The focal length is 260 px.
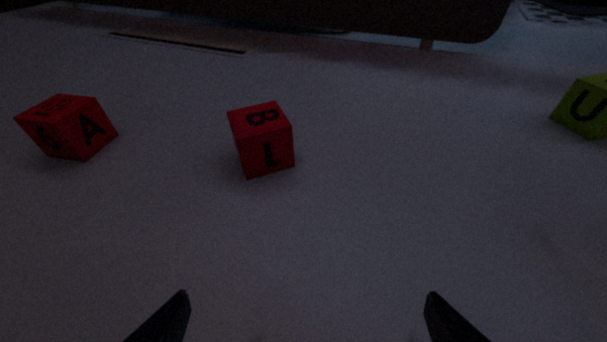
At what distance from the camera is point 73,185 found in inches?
10.30

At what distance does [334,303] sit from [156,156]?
0.784 ft

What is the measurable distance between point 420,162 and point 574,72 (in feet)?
1.19

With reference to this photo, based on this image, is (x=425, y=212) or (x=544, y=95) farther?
(x=544, y=95)

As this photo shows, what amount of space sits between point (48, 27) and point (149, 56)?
41.4cm

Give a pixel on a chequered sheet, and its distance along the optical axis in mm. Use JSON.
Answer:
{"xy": [525, 5], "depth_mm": 690}

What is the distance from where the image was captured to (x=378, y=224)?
0.709 feet

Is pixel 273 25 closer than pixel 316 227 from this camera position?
No

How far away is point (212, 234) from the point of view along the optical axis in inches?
8.48

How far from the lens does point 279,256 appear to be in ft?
0.65

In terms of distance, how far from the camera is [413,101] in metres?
0.36

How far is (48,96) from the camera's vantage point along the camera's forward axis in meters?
0.40

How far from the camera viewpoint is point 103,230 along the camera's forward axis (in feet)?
0.73

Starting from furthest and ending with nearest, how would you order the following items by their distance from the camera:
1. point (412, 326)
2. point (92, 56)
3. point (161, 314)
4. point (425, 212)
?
1. point (92, 56)
2. point (425, 212)
3. point (412, 326)
4. point (161, 314)

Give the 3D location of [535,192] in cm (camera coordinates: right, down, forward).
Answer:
(21.1, 2.0, 23.4)

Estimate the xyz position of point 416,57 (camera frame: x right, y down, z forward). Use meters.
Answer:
(0.204, -0.205, 0.467)

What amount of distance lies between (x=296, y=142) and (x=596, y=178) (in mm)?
294

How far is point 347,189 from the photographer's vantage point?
0.24 m
